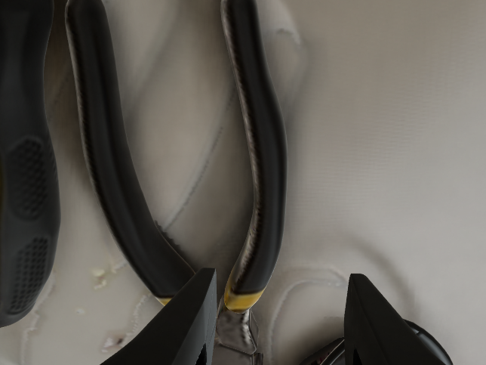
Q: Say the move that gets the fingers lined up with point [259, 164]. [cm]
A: Shift 0.6 cm left and 1.5 cm up.
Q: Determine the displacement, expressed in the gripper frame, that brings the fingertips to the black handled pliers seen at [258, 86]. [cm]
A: Go 0.6 cm left, 3.5 cm up and 2.8 cm forward.
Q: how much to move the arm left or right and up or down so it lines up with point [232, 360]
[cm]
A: Roughly 1.7 cm left and 5.9 cm down.
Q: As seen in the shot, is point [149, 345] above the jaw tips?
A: No.
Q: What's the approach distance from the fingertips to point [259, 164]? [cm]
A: That'd be 2.8 cm.
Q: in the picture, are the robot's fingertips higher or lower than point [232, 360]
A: In the picture, the robot's fingertips appear higher than point [232, 360].
